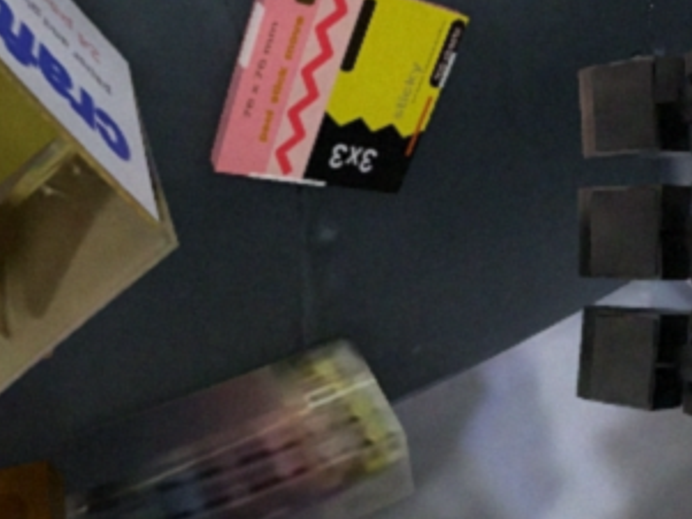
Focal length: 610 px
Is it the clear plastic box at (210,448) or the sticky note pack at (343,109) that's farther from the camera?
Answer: the clear plastic box
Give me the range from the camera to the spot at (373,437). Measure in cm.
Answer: The spot at (373,437) sits about 26.0 cm away.
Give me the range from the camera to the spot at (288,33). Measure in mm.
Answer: Close to 193 mm.
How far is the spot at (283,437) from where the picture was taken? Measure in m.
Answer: 0.267 m or so.
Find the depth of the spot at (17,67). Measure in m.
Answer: Maybe 0.108 m.
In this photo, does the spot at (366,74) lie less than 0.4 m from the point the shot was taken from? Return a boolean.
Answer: True
